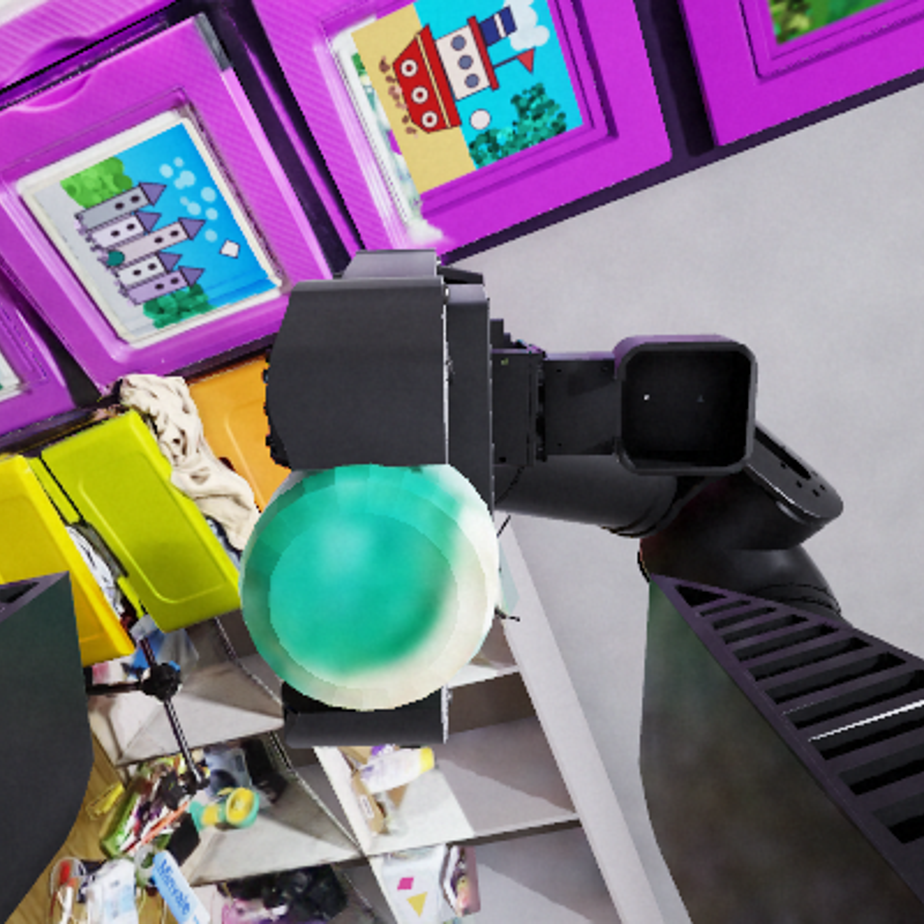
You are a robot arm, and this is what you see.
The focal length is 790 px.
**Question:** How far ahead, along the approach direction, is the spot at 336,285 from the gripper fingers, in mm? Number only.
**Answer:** 61

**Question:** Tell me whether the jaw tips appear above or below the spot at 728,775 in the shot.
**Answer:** above

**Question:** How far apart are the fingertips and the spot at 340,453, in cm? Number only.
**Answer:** 3.3

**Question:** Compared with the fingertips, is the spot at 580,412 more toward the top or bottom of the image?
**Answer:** top

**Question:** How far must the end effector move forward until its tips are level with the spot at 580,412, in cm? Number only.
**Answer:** 20.0

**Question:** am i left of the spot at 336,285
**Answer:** no

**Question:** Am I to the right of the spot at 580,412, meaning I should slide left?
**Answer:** no

